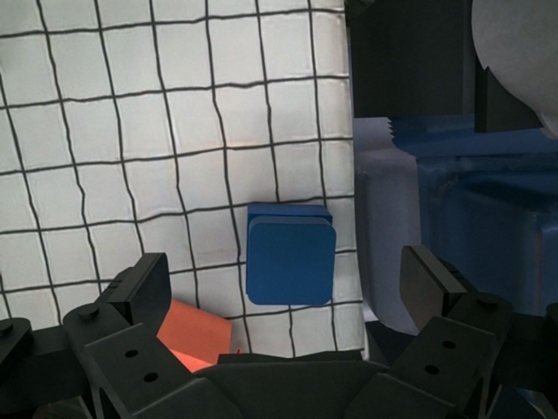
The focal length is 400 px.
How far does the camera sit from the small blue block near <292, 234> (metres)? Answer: Depth: 0.265 m.
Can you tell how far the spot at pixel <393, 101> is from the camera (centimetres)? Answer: Estimated at 46.5 cm.
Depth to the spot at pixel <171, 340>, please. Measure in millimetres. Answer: Around 274 mm.
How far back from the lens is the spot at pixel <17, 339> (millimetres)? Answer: Around 92 mm.
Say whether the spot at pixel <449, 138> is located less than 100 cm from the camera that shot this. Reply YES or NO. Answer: YES
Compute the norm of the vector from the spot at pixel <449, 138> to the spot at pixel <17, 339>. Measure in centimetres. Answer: About 66.8 cm, straight-line.
